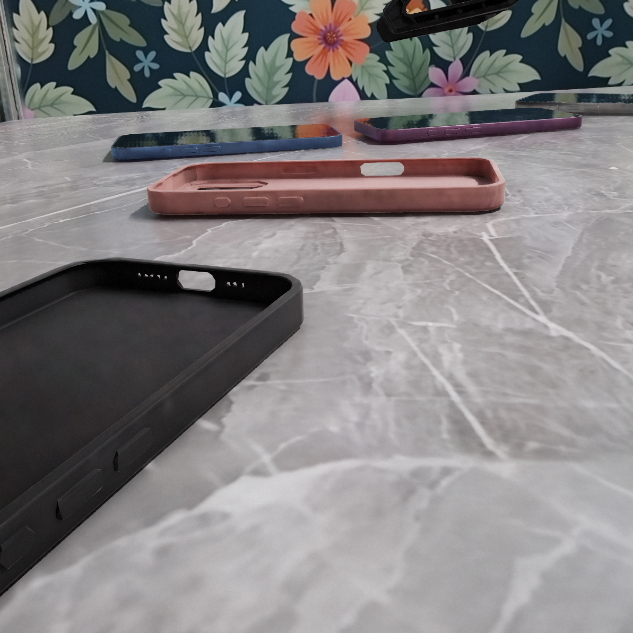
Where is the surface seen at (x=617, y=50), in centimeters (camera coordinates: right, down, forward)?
(33.7, -29.8, 86.4)

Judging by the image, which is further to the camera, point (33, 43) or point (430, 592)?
point (33, 43)

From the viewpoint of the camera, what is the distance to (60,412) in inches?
6.08

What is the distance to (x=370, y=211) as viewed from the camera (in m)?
0.311

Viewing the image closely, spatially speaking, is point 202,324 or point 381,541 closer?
point 381,541

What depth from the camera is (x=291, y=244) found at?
27.6 centimetres

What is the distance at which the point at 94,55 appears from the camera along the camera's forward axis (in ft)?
2.804

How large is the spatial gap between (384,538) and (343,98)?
81.2 cm

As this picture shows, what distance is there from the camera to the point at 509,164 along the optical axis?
0.409m

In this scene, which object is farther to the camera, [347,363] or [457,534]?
[347,363]

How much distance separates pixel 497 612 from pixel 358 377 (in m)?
0.075

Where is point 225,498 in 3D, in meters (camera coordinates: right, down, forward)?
(-0.015, 0.030, 0.126)

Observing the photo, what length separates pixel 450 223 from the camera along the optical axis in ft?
0.966

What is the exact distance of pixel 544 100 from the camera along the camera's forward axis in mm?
622

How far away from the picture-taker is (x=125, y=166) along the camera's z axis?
466mm

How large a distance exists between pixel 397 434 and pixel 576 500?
35 millimetres

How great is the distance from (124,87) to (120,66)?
0.90 inches
